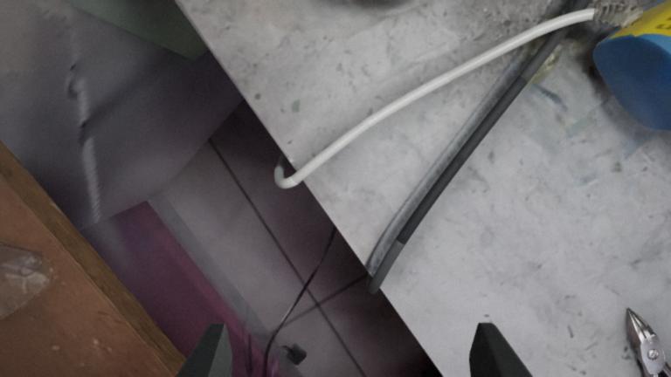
Determine whether point (26, 262) or the white power cord at (470, 66) is closer to the camera.
The white power cord at (470, 66)

In terms of depth, which comes first from the camera: point (18, 262) or point (658, 93)?
Point (658, 93)

Has point (397, 237) got more than 20 inches of space between it and the camera?
No

whats closer to the camera point (532, 29) or the metal nippers at (652, 353)
Point (532, 29)

What's the camera's distance to the dark grey cord at (512, 92)? A rough figure will do. Don't use digits.
Eight inches

How much is the distance from the dark grey cord at (512, 92) to point (658, 93)? A rough figure will do. Don't use digits.
Two inches

